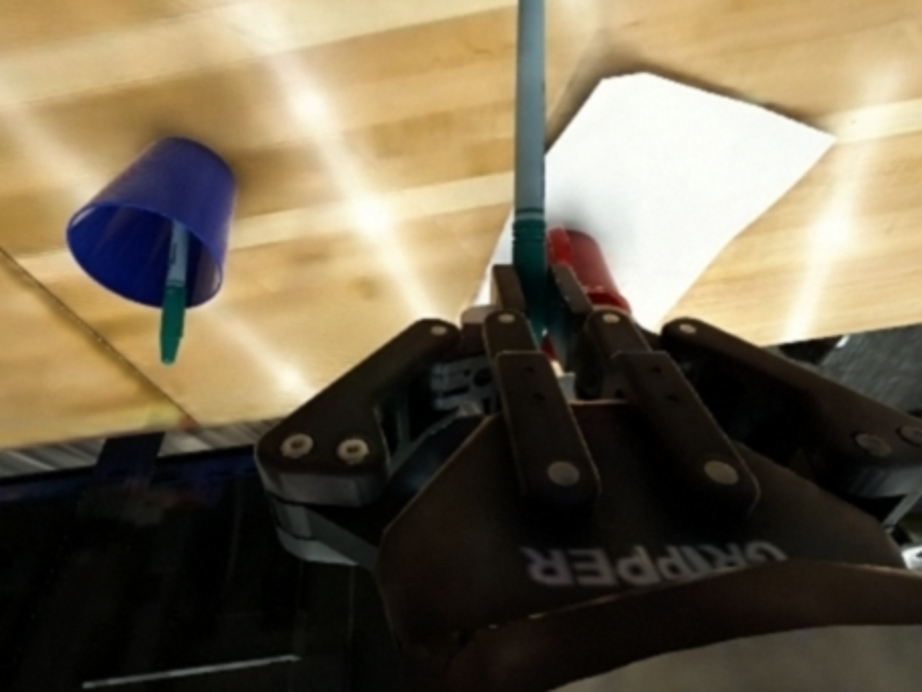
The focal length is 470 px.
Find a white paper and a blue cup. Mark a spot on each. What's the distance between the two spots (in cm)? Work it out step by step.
White paper: at (618, 166), depth: about 35.7 cm
Blue cup: at (128, 226), depth: about 31.9 cm
Difference across the image: about 35.1 cm
Depth difference = 35.7 - 31.9 = 3.8 cm
Straight-line distance = sqrt(difference across the image^2 + depth difference^2) = sqrt(35.1^2 + 3.8^2) = 35.3 cm
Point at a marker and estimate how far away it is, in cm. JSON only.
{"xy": [535, 93], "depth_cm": 15.6}
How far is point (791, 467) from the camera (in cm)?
10.1
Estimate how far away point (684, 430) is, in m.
0.082
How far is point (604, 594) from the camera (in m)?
0.064
